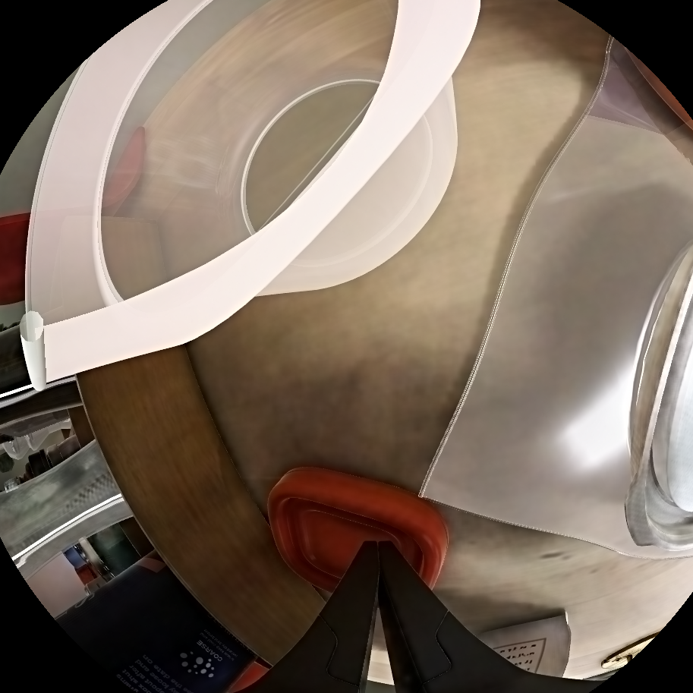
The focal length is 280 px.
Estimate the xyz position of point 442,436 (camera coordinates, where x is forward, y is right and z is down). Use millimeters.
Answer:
(70, 26, 24)

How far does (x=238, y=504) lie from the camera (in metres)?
0.103

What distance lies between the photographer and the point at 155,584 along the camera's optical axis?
0.239 feet

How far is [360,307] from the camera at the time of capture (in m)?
0.074

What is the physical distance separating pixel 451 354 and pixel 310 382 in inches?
1.68

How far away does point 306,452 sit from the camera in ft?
0.299

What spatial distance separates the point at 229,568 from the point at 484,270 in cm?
13.9

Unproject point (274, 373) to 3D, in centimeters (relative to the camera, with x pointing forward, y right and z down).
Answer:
(9.1, -2.4, 0.9)

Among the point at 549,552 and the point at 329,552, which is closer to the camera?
the point at 549,552

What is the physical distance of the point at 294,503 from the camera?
9.0 cm

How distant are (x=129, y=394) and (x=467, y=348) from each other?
113 millimetres

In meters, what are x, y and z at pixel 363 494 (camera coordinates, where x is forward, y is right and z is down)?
(0.075, 0.005, 0.044)

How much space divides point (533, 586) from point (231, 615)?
0.404 feet

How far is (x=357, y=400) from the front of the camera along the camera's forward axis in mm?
79

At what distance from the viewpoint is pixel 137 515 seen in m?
0.066

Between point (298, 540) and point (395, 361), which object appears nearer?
point (395, 361)

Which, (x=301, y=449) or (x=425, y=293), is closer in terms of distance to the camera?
(x=425, y=293)

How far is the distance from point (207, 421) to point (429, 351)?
0.312ft

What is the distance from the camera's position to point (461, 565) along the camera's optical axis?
0.073m

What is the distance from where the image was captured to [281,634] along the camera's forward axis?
8.0 cm

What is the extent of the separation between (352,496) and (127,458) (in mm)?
80
